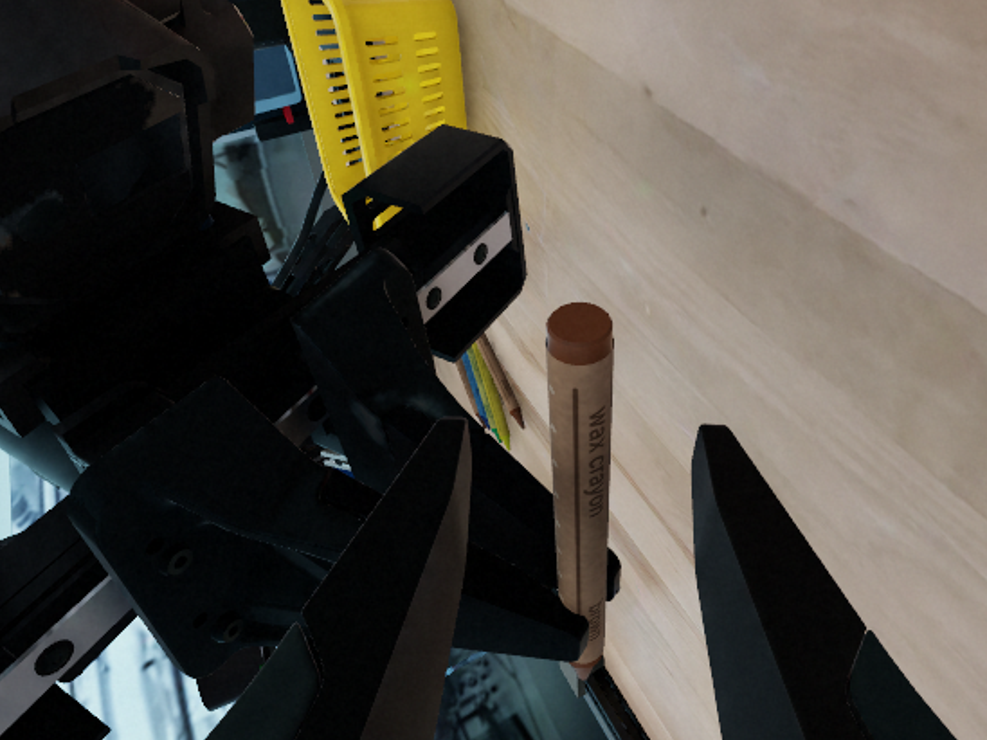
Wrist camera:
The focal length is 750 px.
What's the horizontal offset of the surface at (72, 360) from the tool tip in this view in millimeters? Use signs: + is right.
-89
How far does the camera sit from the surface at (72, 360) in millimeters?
132
